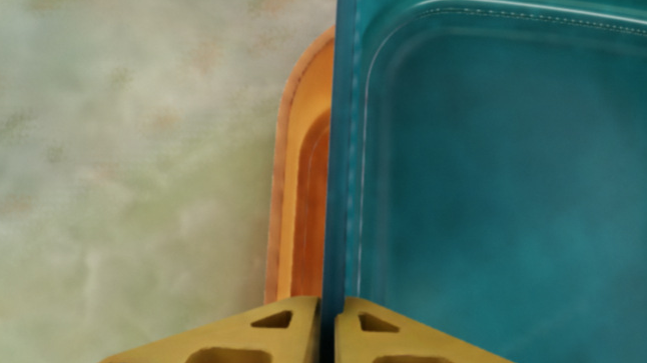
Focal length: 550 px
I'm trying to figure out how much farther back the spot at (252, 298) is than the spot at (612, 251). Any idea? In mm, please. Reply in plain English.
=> Estimated 73 millimeters.
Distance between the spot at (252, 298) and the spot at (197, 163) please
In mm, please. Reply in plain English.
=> It comes to 64 millimeters.
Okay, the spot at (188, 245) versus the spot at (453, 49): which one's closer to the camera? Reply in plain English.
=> The spot at (453, 49), it seems.
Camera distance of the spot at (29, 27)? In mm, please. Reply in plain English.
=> Roughly 242 millimeters from the viewpoint.
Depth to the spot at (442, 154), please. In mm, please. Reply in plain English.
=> The camera is 159 millimeters from the spot at (442, 154).
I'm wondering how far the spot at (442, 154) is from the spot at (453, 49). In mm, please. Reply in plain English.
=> About 34 millimeters, straight-line.
